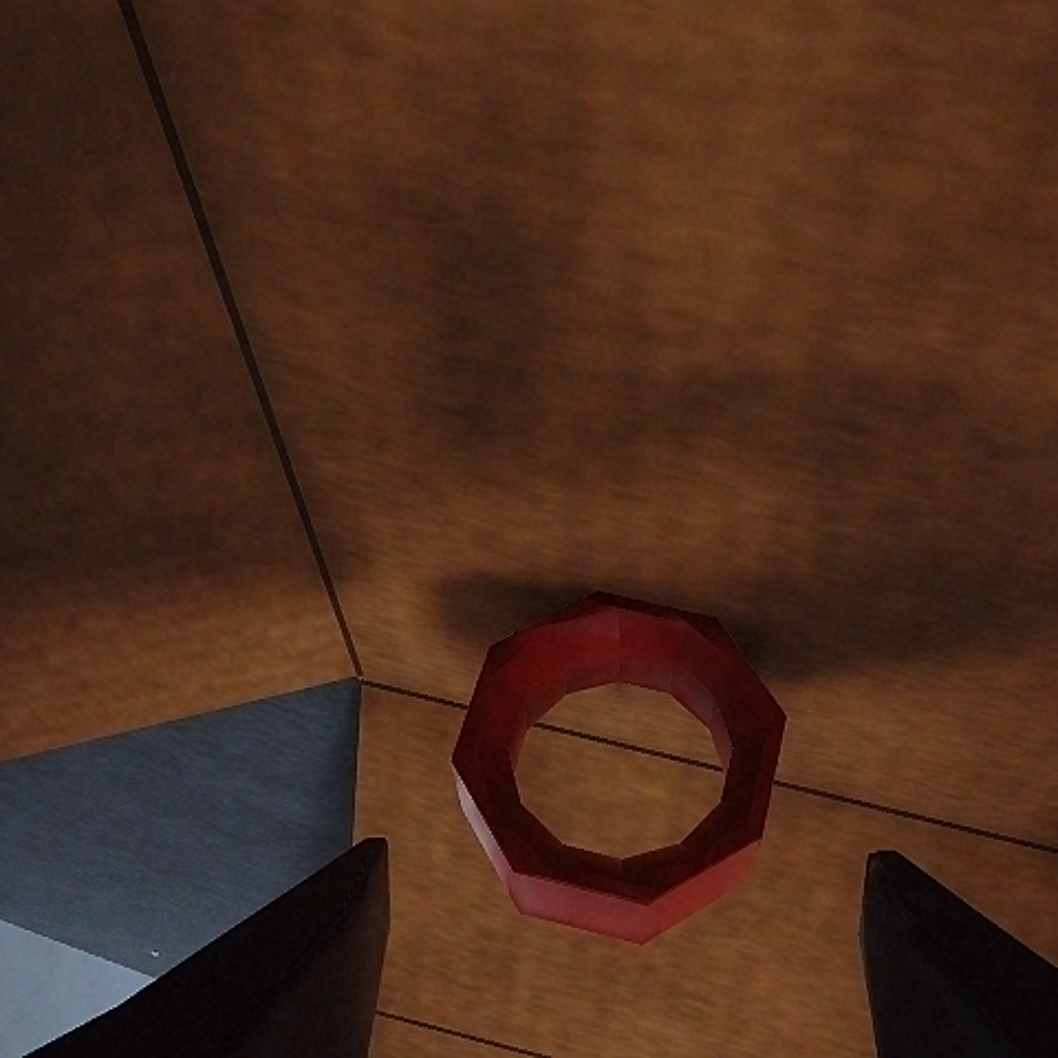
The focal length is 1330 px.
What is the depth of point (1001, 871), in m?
0.177
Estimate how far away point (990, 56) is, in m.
0.077
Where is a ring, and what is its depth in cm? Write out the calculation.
Pixel: (642, 631)
Opposite edges: (572, 927), (656, 604)
Apparent span = √((656 - 572)² + (927 - 604)²) = 334 px
Real span ≈ 3.4 cm
Depth = focal length · real span / apparent span = 1330 · 3.4 / 334 = 13.5 cm
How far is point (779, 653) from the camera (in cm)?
14.6
